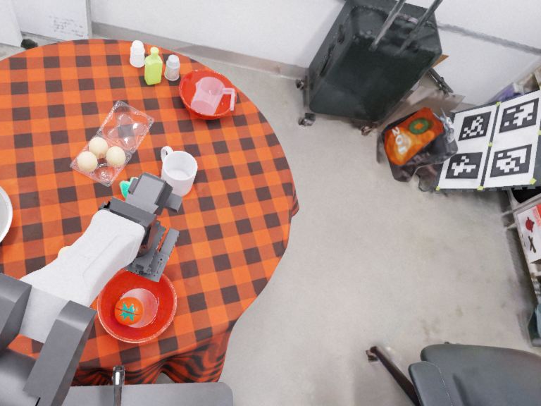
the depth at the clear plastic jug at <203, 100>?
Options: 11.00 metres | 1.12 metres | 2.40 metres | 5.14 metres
1.12 metres
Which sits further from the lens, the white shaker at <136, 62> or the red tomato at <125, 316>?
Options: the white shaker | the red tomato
the white shaker
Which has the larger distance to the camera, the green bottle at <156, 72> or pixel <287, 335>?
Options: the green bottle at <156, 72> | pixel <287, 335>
pixel <287, 335>
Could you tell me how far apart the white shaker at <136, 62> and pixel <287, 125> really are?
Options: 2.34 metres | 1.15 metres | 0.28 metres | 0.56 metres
1.15 metres
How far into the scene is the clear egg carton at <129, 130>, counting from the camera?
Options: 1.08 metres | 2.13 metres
1.08 metres
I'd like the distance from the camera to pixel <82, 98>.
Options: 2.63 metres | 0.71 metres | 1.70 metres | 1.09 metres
1.09 metres
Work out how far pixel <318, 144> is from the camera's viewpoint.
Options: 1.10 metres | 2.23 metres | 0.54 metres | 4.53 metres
2.23 metres
